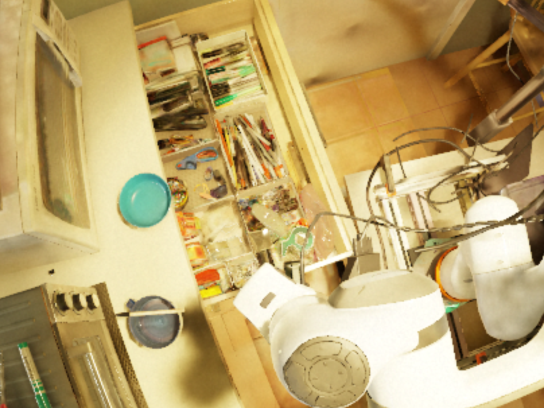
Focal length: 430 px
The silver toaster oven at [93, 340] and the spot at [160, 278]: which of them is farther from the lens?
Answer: The spot at [160, 278].
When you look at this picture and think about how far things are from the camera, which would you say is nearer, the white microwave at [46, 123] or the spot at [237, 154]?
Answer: The white microwave at [46, 123] is closer.
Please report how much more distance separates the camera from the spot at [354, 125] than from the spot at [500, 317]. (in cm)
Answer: Depth difference is 133.2 centimeters.
